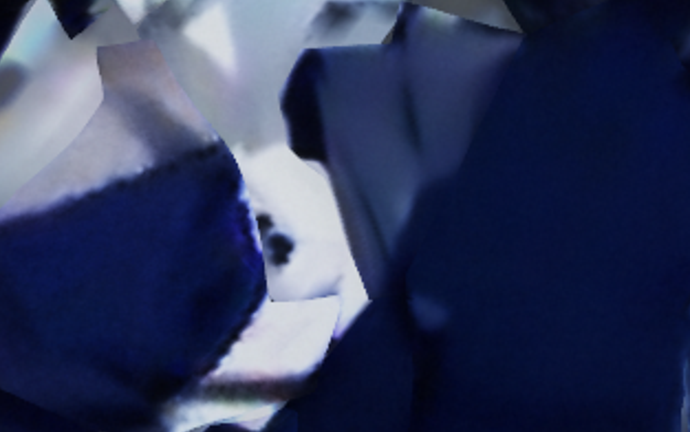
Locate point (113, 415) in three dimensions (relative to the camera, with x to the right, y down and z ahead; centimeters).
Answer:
(-11.6, 10.0, 177.4)

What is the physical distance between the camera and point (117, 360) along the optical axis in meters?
1.782

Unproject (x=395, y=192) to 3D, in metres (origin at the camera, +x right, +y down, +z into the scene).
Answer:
(0.026, -0.012, 1.831)

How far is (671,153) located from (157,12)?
284 millimetres

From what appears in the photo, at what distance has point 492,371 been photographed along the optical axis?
177.3 cm

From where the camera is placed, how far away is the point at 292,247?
6.049 feet

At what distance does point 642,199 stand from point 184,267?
0.241m

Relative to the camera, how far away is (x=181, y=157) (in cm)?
184.4

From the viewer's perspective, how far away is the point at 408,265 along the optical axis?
5.953ft

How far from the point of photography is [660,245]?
182.6 cm

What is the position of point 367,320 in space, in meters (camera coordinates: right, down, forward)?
(0.011, 0.053, 1.806)

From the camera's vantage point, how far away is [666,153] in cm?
185.5

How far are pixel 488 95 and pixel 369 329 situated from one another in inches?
5.76

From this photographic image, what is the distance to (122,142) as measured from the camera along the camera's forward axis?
6.070 ft

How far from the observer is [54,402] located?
69.99 inches

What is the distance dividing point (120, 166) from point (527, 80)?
0.717 ft
